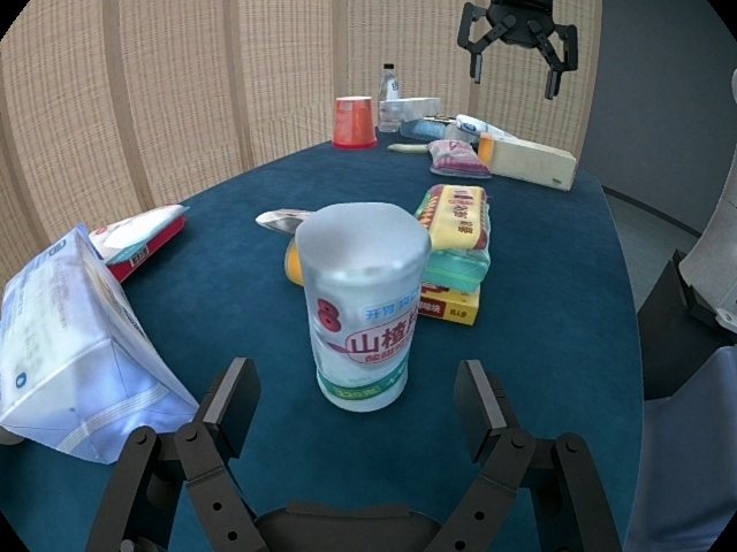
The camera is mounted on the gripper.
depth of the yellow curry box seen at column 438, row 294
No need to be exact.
10 inches
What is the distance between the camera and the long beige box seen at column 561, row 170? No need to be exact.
20 inches
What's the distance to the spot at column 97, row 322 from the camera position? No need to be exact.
4 inches
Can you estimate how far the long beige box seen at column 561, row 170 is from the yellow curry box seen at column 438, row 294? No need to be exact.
19 inches
